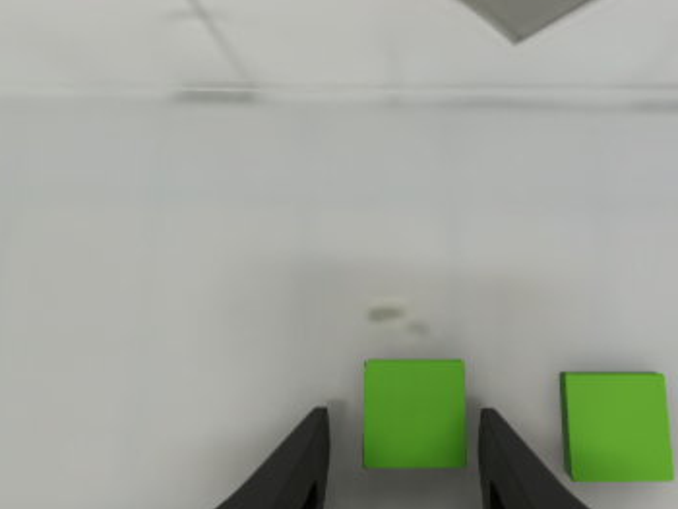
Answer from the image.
Camera-to-green tile located at x=411, y=432 range (cm)? Reply in plain English.
Answer: Looking through the camera, the green tile located at x=411, y=432 is about 10.4 cm away.
Estimate the camera's range to the spot at pixel x=489, y=457. I need it in cm. Reply in plain English.
Answer: Relative to the camera, the spot at pixel x=489, y=457 sits at a depth of 8.7 cm.
Tell me which of the spot at pixel x=274, y=500 and the spot at pixel x=372, y=417 is more distant from the lens. Reply in plain English.
Answer: Checking the spot at pixel x=274, y=500 against the spot at pixel x=372, y=417, the farther from the camera turns out to be the spot at pixel x=372, y=417.
Assess if the spot at pixel x=622, y=380 is at a larger distance from the camera than the spot at pixel x=535, y=488.
Answer: yes
What distance separates the spot at pixel x=237, y=508 from the camera (cm)? Reply in plain English.
Answer: The distance from the camera to the spot at pixel x=237, y=508 is 6.7 cm.
Estimate how far from the lens the spot at pixel x=378, y=399 is. I need it in cm. Reply in plain English.
Answer: The depth of the spot at pixel x=378, y=399 is 10.7 cm.
Estimate, in the real 3D scene, the distance from the green tile located at x=411, y=432 to the spot at pixel x=378, y=399. I need it in cm. Reply in plain English.
Answer: Taking depth into account, the green tile located at x=411, y=432 and the spot at pixel x=378, y=399 are 1.1 cm apart.
